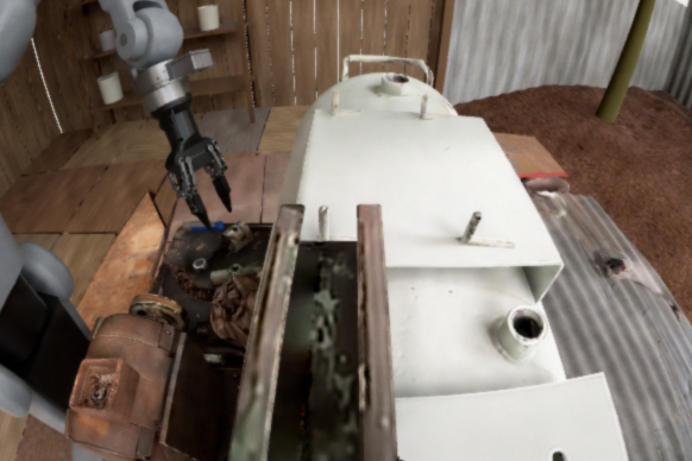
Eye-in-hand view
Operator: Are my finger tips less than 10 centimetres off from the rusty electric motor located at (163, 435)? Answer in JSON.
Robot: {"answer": false}
